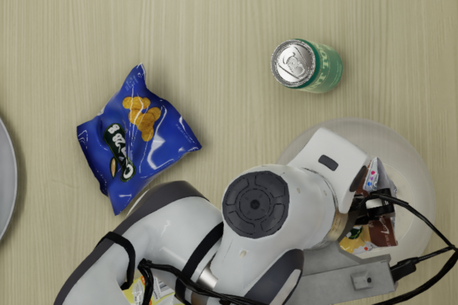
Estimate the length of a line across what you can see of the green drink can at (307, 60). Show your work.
Physical size ~ 5.6 cm
Edges: (301, 90), (311, 41)
Size in the image = sqrt((311 - 301)**2 + (90 - 41)**2) = 50 px
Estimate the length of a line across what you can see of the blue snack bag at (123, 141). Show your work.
Physical size ~ 12.8 cm
Edges: (90, 169), (171, 104)
Size in the image = sqrt((171 - 90)**2 + (169 - 104)**2) = 104 px
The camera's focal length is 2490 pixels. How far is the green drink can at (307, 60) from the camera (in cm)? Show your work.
Distance from the camera = focal length * physical size / size in the image = 2490 * 5.6 / 50 = 278.9 cm
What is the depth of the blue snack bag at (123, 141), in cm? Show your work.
Distance from the camera = focal length * physical size / size in the image = 2490 * 12.8 / 104 = 306.5 cm
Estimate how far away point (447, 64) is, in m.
2.850
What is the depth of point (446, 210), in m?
2.842
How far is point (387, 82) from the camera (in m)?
2.876
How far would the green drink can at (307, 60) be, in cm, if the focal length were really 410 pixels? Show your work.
Distance from the camera = focal length * physical size / size in the image = 410 * 5.6 / 50 = 45.9 cm
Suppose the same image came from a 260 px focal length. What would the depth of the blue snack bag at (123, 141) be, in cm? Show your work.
Distance from the camera = focal length * physical size / size in the image = 260 * 12.8 / 104 = 32.0 cm
